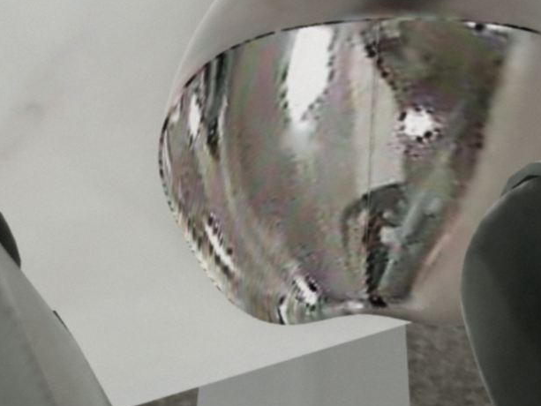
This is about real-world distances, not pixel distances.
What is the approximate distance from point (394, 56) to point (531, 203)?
0.515 feet

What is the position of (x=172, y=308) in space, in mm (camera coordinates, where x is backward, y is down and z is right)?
(-360, 38, -35)

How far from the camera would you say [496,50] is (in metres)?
0.25

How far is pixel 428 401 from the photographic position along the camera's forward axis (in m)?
1.82

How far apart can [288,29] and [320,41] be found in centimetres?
7.9

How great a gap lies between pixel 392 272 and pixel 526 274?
22.8cm

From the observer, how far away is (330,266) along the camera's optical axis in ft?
1.08

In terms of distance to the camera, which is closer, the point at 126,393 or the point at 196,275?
the point at 196,275

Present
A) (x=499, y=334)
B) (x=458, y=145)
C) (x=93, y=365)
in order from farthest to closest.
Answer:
(x=93, y=365), (x=458, y=145), (x=499, y=334)

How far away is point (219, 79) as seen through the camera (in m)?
0.25

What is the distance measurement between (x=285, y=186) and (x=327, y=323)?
83mm

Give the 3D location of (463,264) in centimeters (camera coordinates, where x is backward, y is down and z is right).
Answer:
(-11.8, 0.7, 2.3)

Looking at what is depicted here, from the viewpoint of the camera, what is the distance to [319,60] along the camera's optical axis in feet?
0.86

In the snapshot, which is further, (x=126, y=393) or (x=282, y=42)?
(x=126, y=393)

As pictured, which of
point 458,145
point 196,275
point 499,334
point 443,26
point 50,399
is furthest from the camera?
point 196,275

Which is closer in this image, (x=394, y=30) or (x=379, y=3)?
(x=379, y=3)

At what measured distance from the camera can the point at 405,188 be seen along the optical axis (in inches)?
11.85

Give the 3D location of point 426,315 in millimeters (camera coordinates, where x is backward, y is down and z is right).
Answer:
(-335, 38, 52)

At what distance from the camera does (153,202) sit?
314mm

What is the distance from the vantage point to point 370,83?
0.884ft

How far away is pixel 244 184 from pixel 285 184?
0.01 m

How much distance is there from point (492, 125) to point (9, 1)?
133mm

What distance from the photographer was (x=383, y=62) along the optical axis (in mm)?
263
